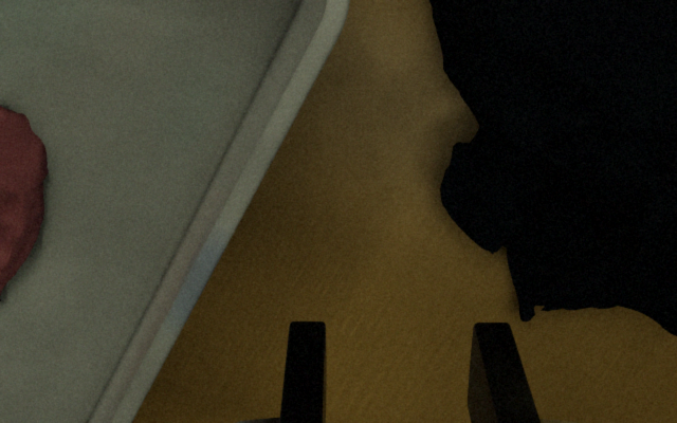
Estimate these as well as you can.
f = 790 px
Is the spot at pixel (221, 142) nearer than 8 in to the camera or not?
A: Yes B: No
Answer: B
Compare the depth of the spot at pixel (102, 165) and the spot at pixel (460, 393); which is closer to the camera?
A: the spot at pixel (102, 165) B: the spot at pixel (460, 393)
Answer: A
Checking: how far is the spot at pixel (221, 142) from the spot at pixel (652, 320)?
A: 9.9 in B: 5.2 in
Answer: A
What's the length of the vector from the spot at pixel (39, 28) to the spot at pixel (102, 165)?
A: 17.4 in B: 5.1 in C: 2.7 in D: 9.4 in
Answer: C
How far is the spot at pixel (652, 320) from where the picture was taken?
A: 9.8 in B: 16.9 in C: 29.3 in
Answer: B
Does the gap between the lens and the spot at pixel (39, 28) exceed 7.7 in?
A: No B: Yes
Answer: B
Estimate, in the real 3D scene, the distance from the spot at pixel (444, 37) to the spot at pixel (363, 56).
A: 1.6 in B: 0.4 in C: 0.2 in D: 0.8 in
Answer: A
